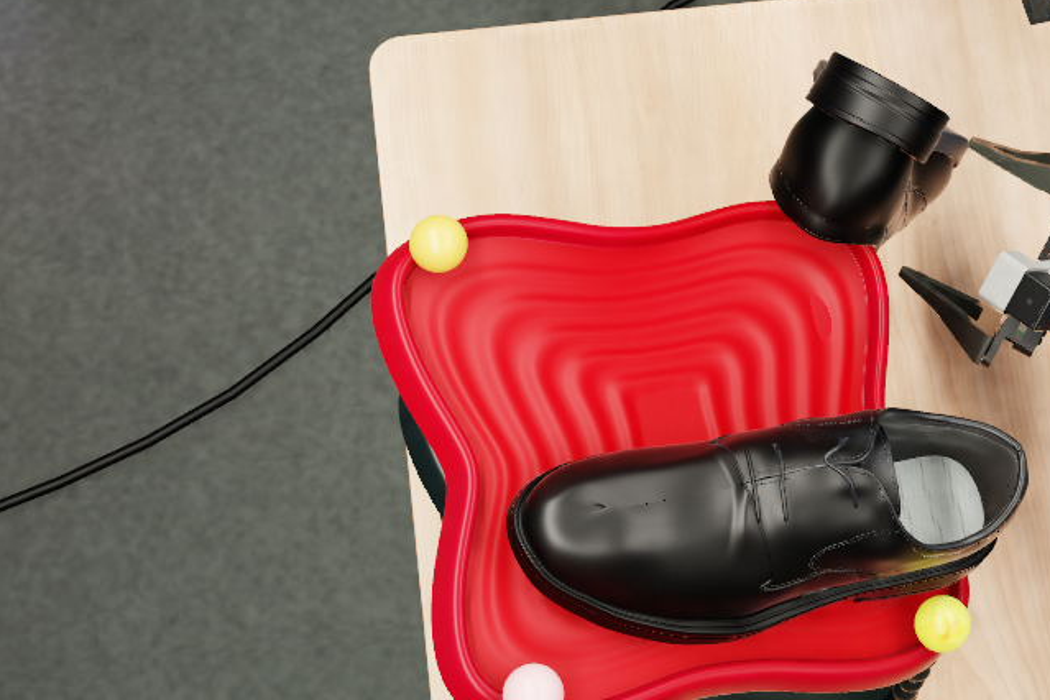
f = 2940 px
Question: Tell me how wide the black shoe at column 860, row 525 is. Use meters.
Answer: 0.1 m.

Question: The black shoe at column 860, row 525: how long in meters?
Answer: 0.3 m.

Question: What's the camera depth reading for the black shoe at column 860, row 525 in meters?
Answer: 1.5 m.

